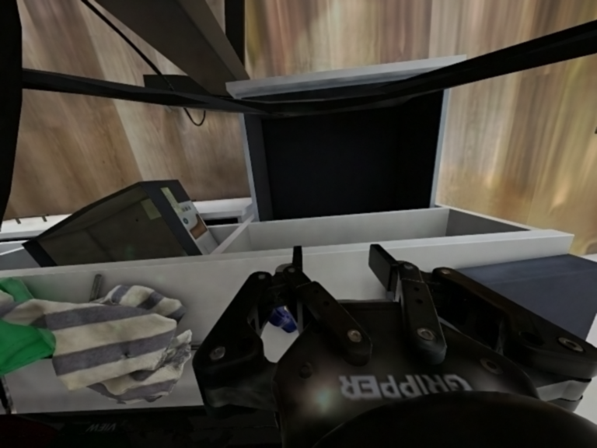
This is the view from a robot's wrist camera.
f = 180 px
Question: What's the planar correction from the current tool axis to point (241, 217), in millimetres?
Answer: 198 mm to the left and 62 mm down

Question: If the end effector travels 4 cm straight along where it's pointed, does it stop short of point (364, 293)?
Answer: yep

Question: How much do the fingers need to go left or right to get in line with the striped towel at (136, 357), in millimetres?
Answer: 239 mm to the left

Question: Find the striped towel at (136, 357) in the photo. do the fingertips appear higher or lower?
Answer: higher

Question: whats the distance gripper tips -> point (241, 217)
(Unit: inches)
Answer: 15.9 in

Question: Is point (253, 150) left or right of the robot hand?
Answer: left

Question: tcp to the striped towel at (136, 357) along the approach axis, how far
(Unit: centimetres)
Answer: 1.7 cm

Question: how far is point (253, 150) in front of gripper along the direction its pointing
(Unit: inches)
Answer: 14.7 in

